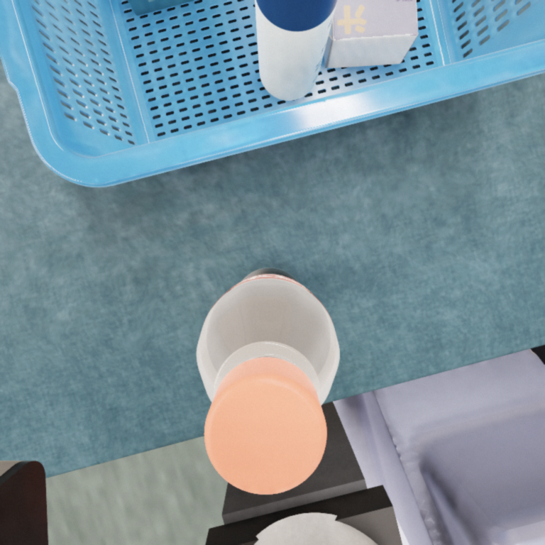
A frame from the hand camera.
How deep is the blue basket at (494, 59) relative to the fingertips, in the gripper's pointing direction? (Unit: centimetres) Approximately 14.7 centimeters.
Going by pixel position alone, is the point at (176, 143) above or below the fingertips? Above.
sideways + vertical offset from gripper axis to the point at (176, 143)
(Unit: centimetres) 6.1 centimeters to the left, then 10.6 centimeters up.
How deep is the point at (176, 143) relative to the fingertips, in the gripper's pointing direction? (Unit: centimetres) Approximately 14.6 centimeters.
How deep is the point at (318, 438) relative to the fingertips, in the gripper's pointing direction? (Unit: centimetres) Approximately 1.8 centimeters.
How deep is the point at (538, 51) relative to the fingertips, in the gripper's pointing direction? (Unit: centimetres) Approximately 14.7 centimeters.
